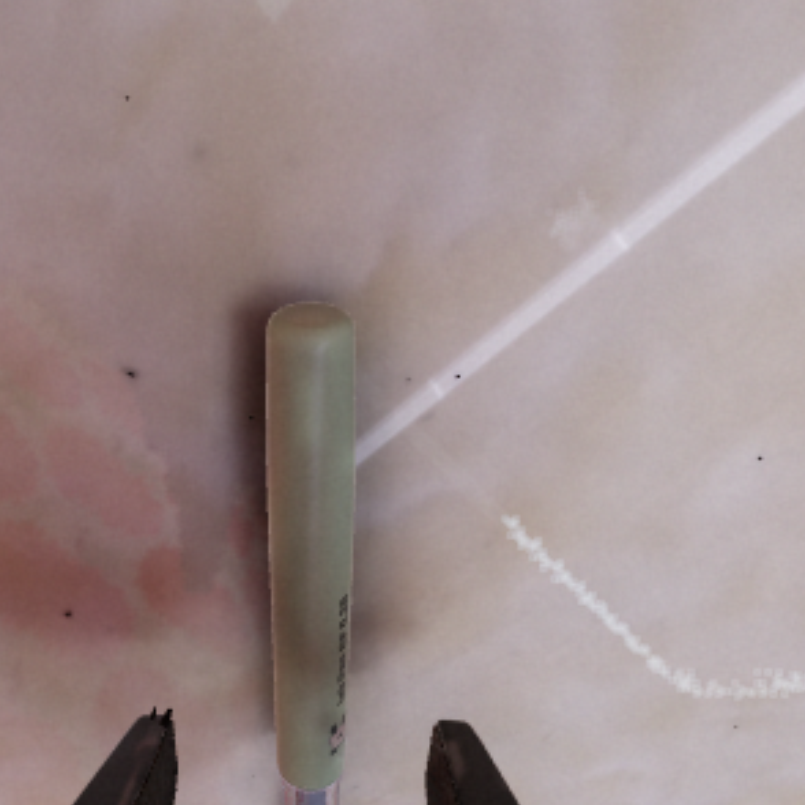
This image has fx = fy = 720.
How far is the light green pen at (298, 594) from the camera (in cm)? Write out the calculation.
Real size ≈ 1.1 cm
Edges: (271, 594), (350, 594)
Size in pixels = 350 − 271 = 79 px
Depth = focal length × real size ÷ size in pixels = 720 × 1.1 ÷ 79 = 10.0 cm
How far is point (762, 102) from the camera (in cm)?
7.1
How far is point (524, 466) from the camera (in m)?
0.097
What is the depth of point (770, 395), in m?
0.090
